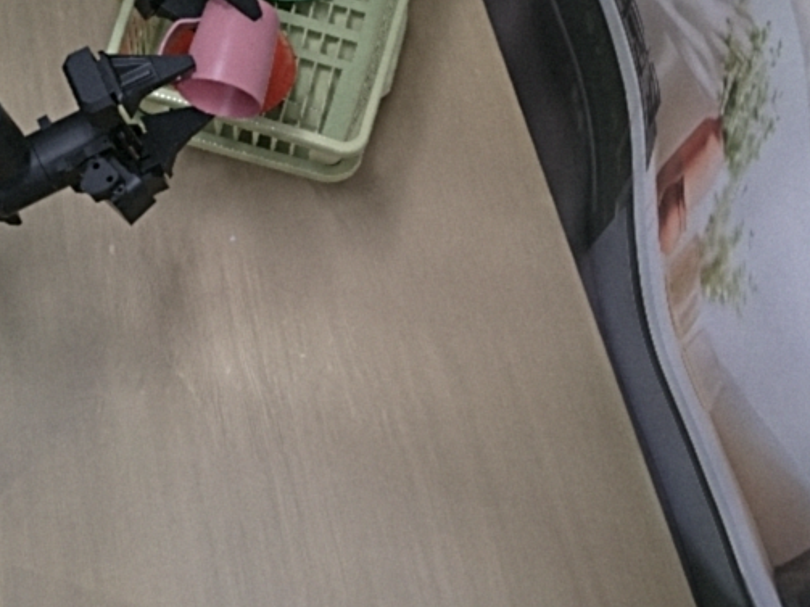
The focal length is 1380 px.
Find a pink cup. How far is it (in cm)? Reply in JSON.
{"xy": [226, 79], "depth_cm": 117.1}
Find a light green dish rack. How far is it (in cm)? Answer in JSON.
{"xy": [353, 73], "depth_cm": 157.6}
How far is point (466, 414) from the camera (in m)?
1.451
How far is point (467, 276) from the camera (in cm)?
153.1
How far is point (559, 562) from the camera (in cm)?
138.8
